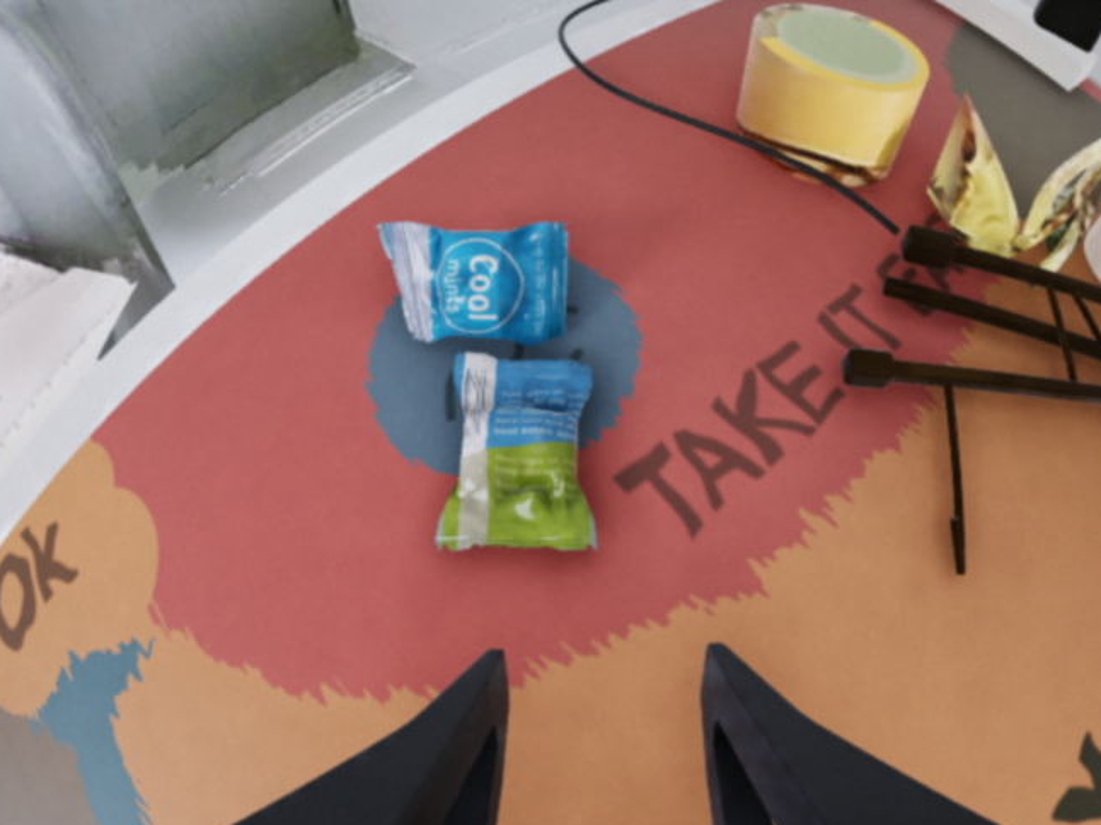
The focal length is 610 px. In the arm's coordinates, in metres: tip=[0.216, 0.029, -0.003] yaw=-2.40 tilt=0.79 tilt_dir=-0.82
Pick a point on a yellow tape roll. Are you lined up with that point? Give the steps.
Yellow tape roll: at (864, 106)
Going straight down, the gripper lands at: (603, 679)
Offset right in the image ≈ 0.095 m
Offset up in the image ≈ 0.188 m
Image right, in the arm's axes = (cos(yaw), sin(yaw)) = (cos(-2.40), sin(-2.40)) = (-0.737, -0.675)
Image up, in the arm's axes = (-sin(yaw), cos(yaw)) = (0.675, -0.737)
Move = offset right × image right + offset up × image up = 0.095 × (-0.737, -0.675) + 0.188 × (0.675, -0.737) = (0.057, -0.203) m
Goal = tip + move = (0.216, 0.029) + (0.057, -0.203) = (0.273, -0.174) m
Length of the move = √(0.057² + (-0.203)²) = 0.211 m
Lined up (within 0.02 m)? 0.211 ≥ 0.02, so no
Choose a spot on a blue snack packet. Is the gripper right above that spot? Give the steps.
Blue snack packet: at (507, 275)
Going straight down, the gripper lands at: (603, 679)
Offset right in the image ≈ -0.031 m
Offset up in the image ≈ 0.115 m
Image right, in the arm's axes = (cos(yaw), sin(yaw)) = (cos(-2.40), sin(-2.40)) = (-0.737, -0.675)
Image up, in the arm's axes = (-sin(yaw), cos(yaw)) = (0.675, -0.737)
Move = offset right × image right + offset up × image up = -0.031 × (-0.737, -0.675) + 0.115 × (0.675, -0.737) = (0.100, -0.064) m
Goal = tip + move = (0.216, 0.029) + (0.100, -0.064) = (0.316, -0.035) m
Length of the move = √(0.100² + (-0.064)²) = 0.119 m
Lined up (within 0.02 m)? 0.119 ≥ 0.02, so no
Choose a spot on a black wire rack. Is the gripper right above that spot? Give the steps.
Black wire rack: at (863, 363)
Going straight down, the gripper lands at: (603, 679)
Offset right in the image ≈ 0.079 m
Offset up in the image ≈ 0.089 m
Image right, in the arm's axes = (cos(yaw), sin(yaw)) = (cos(-2.40), sin(-2.40)) = (-0.737, -0.675)
Image up, in the arm's axes = (-sin(yaw), cos(yaw)) = (0.675, -0.737)
Move = offset right × image right + offset up × image up = 0.079 × (-0.737, -0.675) + 0.089 × (0.675, -0.737) = (0.002, -0.119) m
Goal = tip + move = (0.216, 0.029) + (0.002, -0.119) = (0.218, -0.090) m
Length of the move = √(0.002² + (-0.119)²) = 0.119 m
Lined up (within 0.02 m)? 0.119 ≥ 0.02, so no
